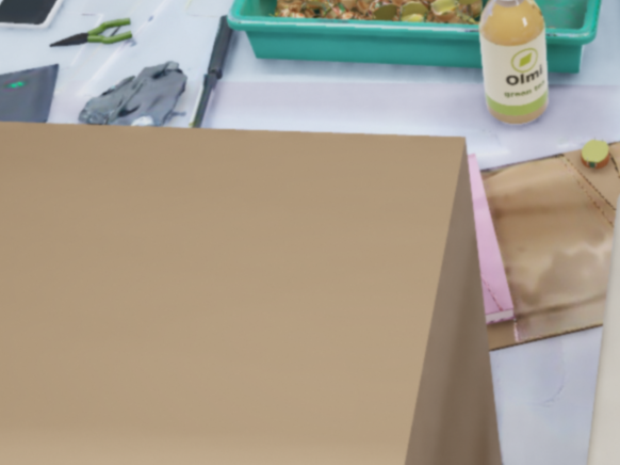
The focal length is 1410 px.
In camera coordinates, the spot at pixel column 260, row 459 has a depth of 0.8 m.
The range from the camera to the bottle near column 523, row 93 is 1.5 m.
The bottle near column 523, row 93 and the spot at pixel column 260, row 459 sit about 0.8 m from each other.
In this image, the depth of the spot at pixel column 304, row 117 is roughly 1.6 m.
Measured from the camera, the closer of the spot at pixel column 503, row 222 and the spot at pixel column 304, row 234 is the spot at pixel column 304, row 234.
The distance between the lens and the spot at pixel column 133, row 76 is 1.7 m.
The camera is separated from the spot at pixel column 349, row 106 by 1.6 m.
